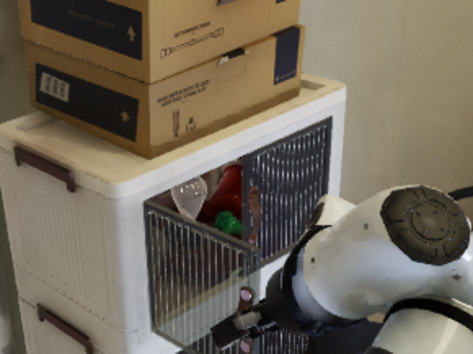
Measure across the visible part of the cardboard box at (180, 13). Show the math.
Physical size ≈ 39.9 cm
Edge pixels: (21, 23), (300, 6)
Size in the image = √((300 − 21)² + (23 − 6)²) = 280 px
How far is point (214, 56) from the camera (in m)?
1.103
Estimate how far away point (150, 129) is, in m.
1.070
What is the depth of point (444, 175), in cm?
249.3
